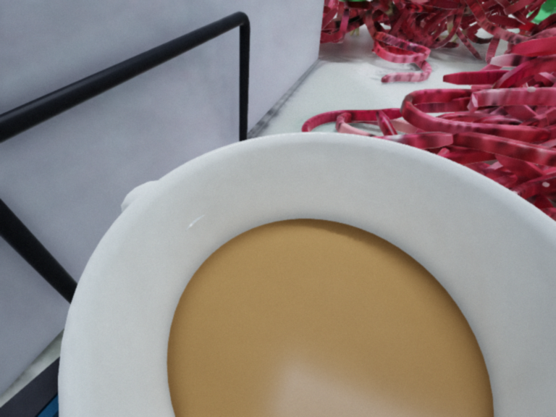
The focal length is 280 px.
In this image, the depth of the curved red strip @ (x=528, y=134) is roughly 166mm.
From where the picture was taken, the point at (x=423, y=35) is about 417mm away.
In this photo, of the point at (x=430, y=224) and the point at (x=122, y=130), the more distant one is the point at (x=122, y=130).
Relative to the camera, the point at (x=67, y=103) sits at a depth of 87mm.
